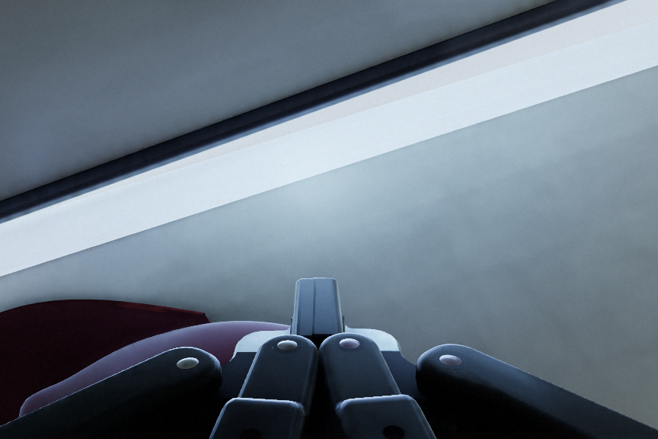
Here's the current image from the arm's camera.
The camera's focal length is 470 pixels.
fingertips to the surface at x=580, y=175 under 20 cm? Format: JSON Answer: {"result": true}
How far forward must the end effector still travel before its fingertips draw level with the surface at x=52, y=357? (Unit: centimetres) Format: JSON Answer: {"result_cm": 5.2}
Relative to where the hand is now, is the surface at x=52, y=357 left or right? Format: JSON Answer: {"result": "left"}
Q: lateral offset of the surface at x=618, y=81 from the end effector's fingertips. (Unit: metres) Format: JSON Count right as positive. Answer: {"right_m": 0.124}
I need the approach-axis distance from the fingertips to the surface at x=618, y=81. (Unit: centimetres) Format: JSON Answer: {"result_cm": 7.2}
